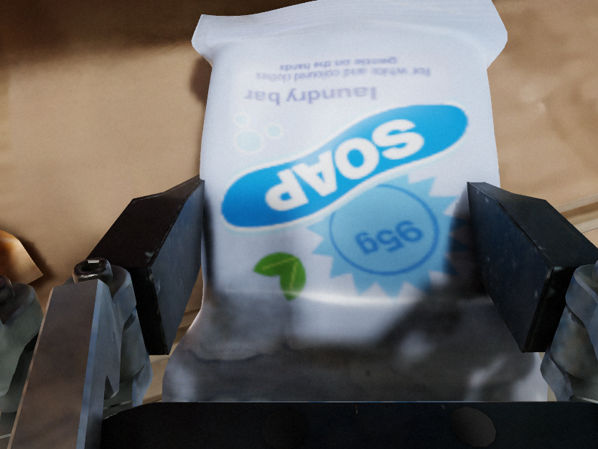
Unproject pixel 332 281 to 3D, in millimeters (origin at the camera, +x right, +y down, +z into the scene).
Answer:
(8, 14, 105)

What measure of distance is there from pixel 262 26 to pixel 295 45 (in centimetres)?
2.6

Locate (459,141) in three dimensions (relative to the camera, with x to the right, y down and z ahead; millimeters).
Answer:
(43, -22, 114)

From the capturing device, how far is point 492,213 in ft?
0.315

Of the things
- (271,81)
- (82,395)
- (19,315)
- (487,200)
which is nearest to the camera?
(82,395)

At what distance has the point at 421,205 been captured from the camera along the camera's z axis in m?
0.111

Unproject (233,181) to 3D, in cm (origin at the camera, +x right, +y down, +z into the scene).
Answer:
(-1.6, -1.1, 11.1)

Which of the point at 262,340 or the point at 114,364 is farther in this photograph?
the point at 262,340

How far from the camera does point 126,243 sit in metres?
0.081

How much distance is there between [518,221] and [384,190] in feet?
0.114

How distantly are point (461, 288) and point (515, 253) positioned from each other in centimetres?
2.1

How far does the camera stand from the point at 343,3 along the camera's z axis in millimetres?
148

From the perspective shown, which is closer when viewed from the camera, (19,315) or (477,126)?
(19,315)

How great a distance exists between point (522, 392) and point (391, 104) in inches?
3.18

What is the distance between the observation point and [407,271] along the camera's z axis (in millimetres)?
106

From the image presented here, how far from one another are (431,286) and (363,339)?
21mm

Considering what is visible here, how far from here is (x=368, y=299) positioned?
0.104m

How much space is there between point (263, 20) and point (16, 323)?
12.0cm

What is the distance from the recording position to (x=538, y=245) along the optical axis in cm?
7.9

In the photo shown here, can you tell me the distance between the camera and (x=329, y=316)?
104mm

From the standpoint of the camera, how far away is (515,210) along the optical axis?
0.091 metres

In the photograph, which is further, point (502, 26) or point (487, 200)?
point (502, 26)

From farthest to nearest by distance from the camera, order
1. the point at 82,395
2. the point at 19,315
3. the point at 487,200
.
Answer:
the point at 487,200, the point at 19,315, the point at 82,395
